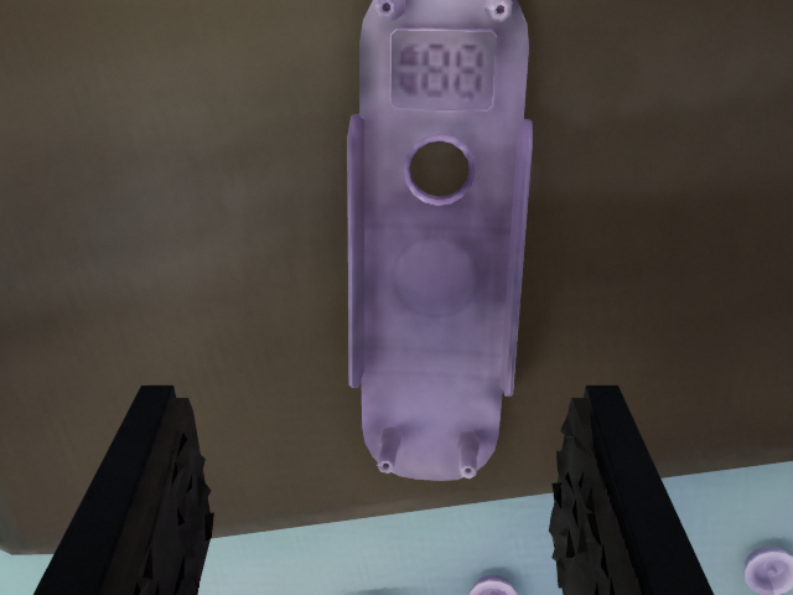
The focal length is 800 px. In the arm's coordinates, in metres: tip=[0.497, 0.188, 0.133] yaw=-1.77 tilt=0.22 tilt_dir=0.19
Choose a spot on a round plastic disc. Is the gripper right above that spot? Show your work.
Round plastic disc: at (765, 562)
Spot straight below the gripper: (408, 321)
Error right in the image ≈ 0.077 m
Error up in the image ≈ -0.057 m
Image right, in the arm's axes = (cos(yaw), sin(yaw)) = (cos(-1.77), sin(-1.77)) = (-0.198, -0.980)
Image up, in the arm's axes = (-sin(yaw), cos(yaw)) = (0.980, -0.198)
Move = error right · image right + error up · image up = 0.077 · (-0.198, -0.980) + (-0.057) · (0.980, -0.198) = (-0.071, -0.064) m
Target = tip + move = (0.497, 0.188) + (-0.071, -0.064) = (0.426, 0.124) m
Distance to move = √((-0.071)² + (-0.064)²) = 0.096 m
Lined up (within 0.02 m)? 0.096 ≥ 0.02, so no
